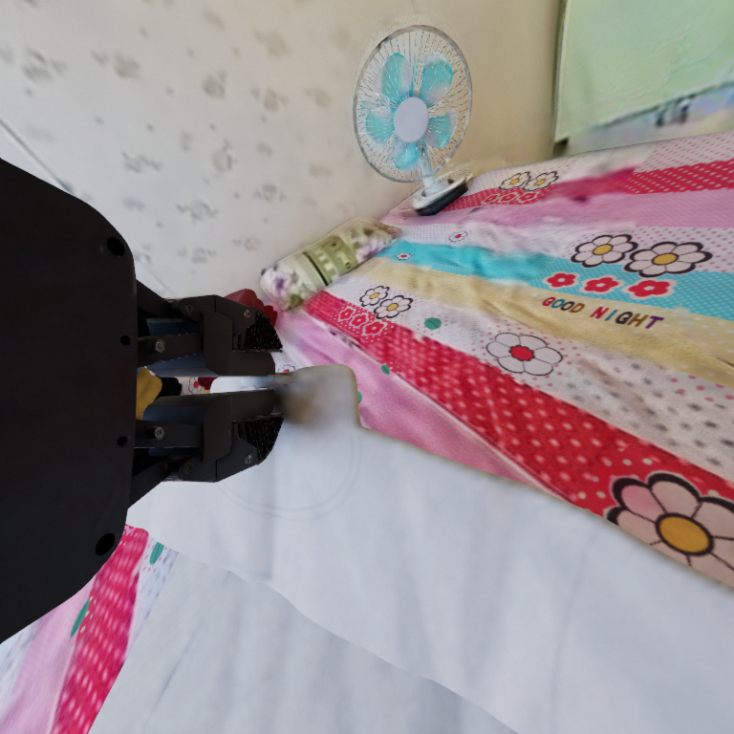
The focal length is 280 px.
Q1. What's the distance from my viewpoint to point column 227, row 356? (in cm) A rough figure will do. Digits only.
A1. 13

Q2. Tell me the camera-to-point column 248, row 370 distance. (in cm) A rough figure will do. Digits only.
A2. 15

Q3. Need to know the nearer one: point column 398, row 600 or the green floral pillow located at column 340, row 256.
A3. point column 398, row 600

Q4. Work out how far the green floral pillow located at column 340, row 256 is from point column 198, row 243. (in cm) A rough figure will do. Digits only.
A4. 45

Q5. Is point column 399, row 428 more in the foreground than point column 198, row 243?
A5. Yes

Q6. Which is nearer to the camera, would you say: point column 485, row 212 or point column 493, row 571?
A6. point column 493, row 571

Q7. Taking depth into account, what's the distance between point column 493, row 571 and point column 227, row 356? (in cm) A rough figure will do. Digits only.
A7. 14

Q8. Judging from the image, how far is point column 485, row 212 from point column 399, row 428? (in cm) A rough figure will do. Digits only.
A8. 71

